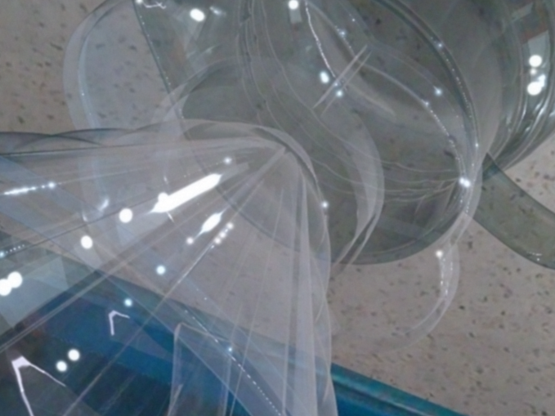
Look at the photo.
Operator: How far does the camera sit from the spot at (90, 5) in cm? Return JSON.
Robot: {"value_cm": 31.6}
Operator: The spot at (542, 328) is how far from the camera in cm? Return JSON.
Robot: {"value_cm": 29.9}
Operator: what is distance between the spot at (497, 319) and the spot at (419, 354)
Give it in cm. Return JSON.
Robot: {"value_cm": 4.6}
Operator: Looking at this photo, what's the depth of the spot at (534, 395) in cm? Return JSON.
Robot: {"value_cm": 32.1}
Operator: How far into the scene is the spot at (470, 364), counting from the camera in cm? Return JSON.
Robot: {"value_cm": 32.8}
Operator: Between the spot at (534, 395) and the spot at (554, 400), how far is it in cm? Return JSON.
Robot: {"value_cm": 0.9}
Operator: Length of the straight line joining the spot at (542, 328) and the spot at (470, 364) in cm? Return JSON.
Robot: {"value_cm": 4.2}
